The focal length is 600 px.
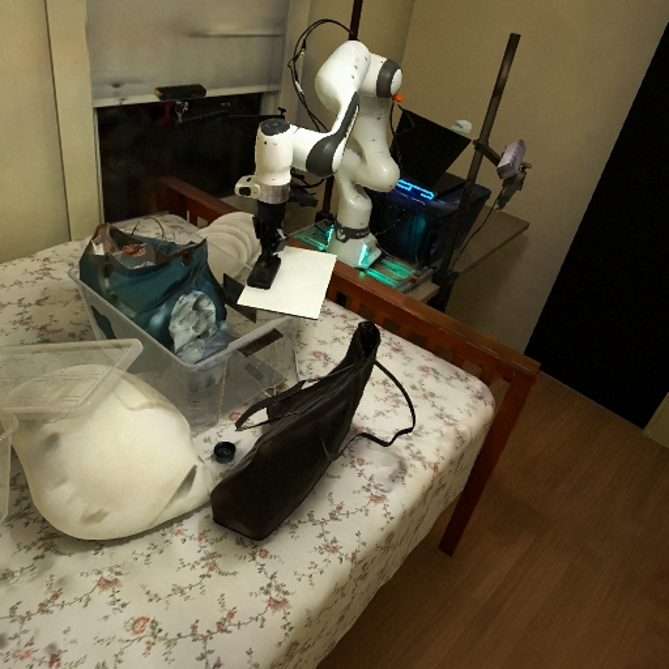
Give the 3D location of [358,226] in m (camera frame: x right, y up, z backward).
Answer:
(0.081, 0.363, -2.008)

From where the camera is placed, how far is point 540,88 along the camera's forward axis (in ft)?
9.09

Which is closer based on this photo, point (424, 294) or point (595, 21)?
point (424, 294)

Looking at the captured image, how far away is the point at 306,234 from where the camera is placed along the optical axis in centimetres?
226.2

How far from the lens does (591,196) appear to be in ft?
9.14

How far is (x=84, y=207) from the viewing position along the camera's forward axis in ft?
7.23

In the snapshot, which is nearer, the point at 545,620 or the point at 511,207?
the point at 545,620

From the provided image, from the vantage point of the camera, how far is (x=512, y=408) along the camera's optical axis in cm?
180.6

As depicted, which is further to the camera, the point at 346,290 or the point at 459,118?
the point at 459,118

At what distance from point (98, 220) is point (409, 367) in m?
1.33

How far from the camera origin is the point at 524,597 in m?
2.14

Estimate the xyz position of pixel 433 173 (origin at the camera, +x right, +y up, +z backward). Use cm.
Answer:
(35.7, 58.4, -216.1)

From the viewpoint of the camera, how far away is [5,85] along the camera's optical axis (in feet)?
5.97

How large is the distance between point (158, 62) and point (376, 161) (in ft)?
3.09

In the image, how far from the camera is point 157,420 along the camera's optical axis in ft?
4.37

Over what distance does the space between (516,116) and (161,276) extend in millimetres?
2114

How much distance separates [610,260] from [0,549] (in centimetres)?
267.0
